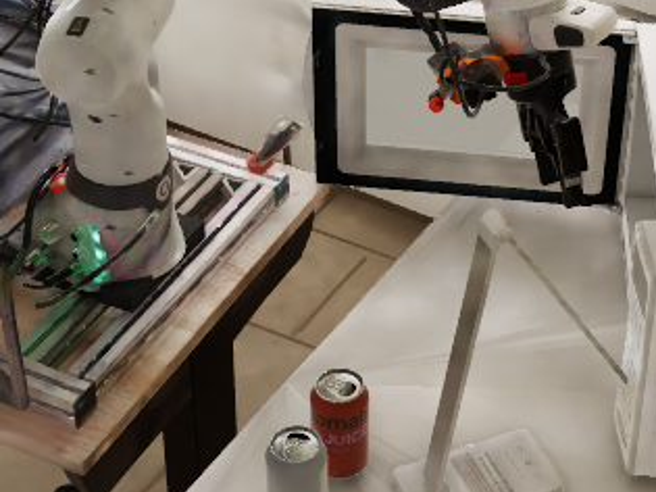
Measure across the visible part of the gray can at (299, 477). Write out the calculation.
True span ≈ 6.3 cm
Edge pixels: (267, 479), (326, 477)
Span in pixels = √((326 − 267)² + (479 − 477)²) = 59 px
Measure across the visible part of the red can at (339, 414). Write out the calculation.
True span ≈ 12.9 cm
Edge pixels: (339, 367), (339, 479)
Span in pixels = 479 − 367 = 112 px
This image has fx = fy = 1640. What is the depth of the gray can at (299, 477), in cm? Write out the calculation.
Distance from the camera = focal length × true span ÷ span in pixels = 1640 × 6.3 ÷ 59 = 175.1 cm
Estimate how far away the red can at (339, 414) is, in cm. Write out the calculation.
Distance from the camera = focal length × true span ÷ span in pixels = 1640 × 12.9 ÷ 112 = 188.9 cm
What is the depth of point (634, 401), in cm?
182.9
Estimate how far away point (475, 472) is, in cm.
187.2
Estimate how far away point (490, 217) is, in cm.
164.5
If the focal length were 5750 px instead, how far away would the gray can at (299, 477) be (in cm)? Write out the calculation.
Distance from the camera = focal length × true span ÷ span in pixels = 5750 × 6.3 ÷ 59 = 614.0 cm
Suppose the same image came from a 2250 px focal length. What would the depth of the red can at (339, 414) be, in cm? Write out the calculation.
Distance from the camera = focal length × true span ÷ span in pixels = 2250 × 12.9 ÷ 112 = 259.2 cm
